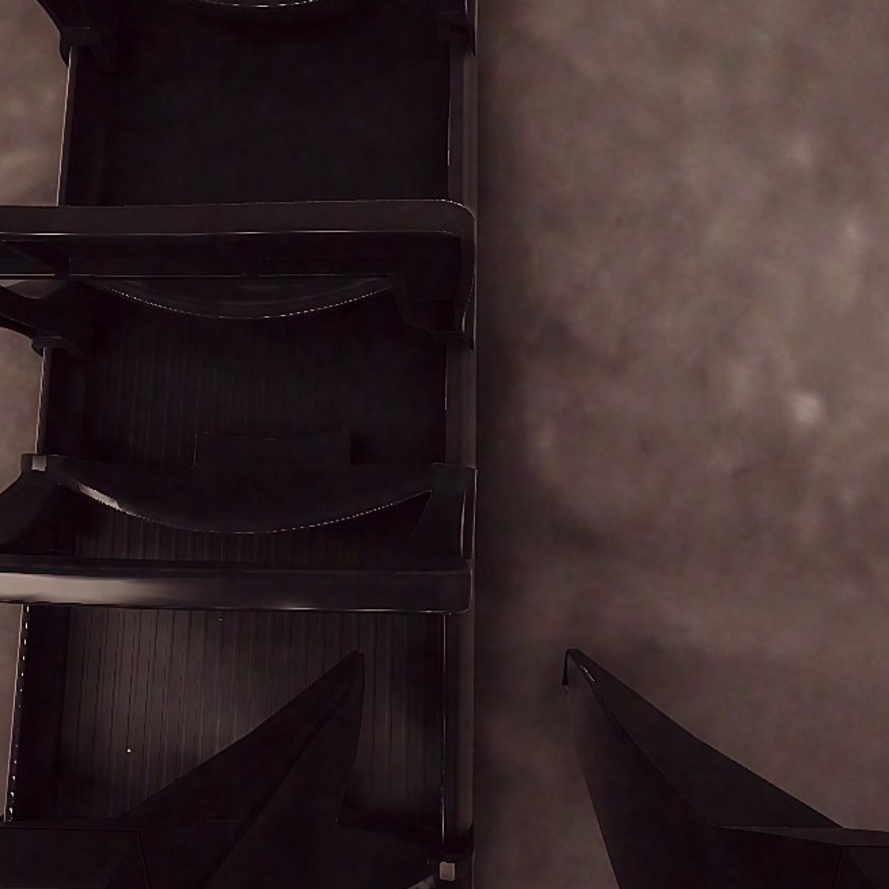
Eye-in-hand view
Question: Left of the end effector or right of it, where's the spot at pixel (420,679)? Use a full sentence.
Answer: Relative to the gripper, the spot at pixel (420,679) is on the left.

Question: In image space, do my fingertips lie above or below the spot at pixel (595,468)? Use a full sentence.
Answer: In the photo, the fingertips are below the spot at pixel (595,468).

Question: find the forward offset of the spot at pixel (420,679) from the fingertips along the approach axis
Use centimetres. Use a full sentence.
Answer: Counting only the direction the gripper points, the spot at pixel (420,679) is ahead of the jaw tips by 0.7 centimetres.

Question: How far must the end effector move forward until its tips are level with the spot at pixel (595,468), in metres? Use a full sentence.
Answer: Only counting the approach direction, the spot at pixel (595,468) is forward of the fingertip plane by 0.036 metres.

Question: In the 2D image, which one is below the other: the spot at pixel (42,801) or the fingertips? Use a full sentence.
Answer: In the 2D image, the spot at pixel (42,801) is below the fingertips.

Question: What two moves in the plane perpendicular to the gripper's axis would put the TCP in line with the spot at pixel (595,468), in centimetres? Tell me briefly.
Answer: Shift 3.6 centimetres right and 4.0 centimetres up.

